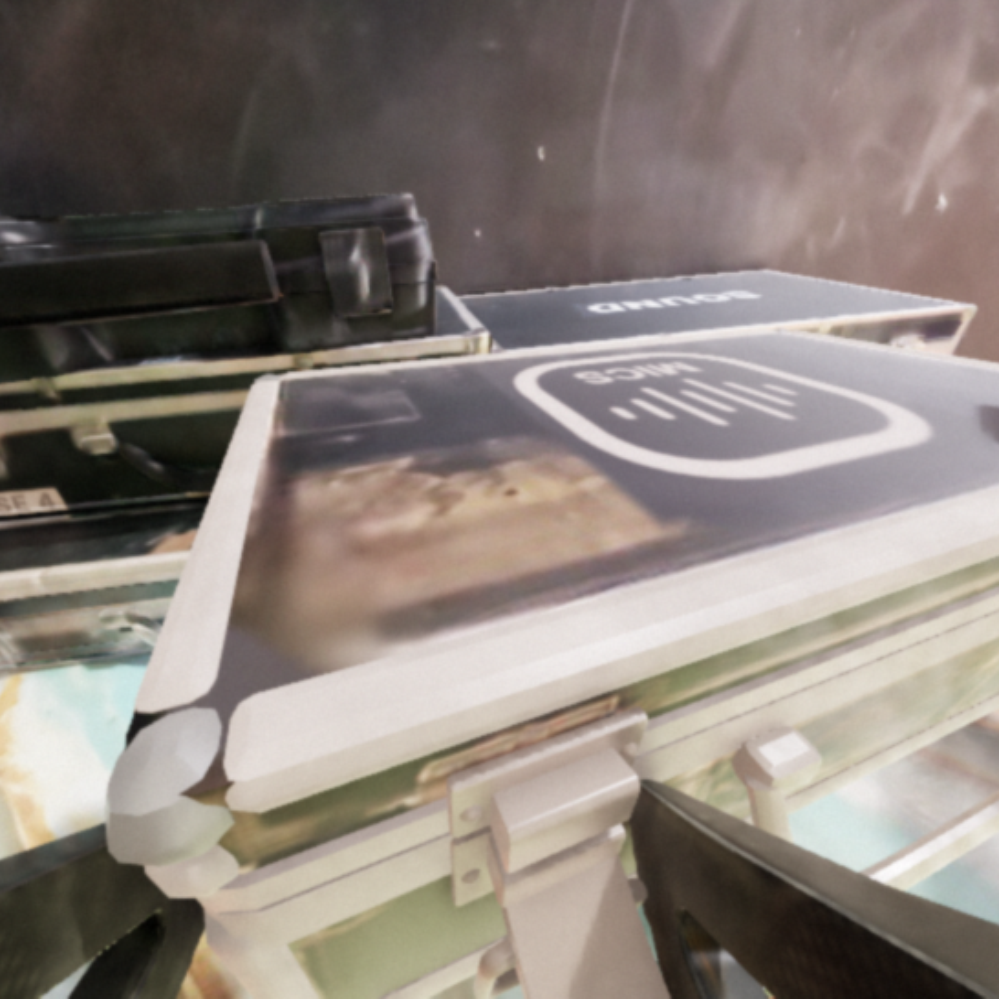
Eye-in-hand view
the spot at pixel x=930, y=467 lateral offset relative to the gripper ... right: 10.3 cm
fingertip plane to the black carry case at x=246, y=284 ... 19.5 cm
fingertip aim correction toward the black carry case at x=246, y=284 ... left: 13.2 cm, then up: 18.9 cm
TCP move to the spot at pixel x=789, y=451 (L/R, U/D, F/B) ... right: 8.0 cm, then up: 6.1 cm, then forward: 2.6 cm
the spot at pixel x=826, y=359 L/R of the jaws ... right
Image vertical correction to aim the jaws at the spot at pixel x=826, y=359 ... up
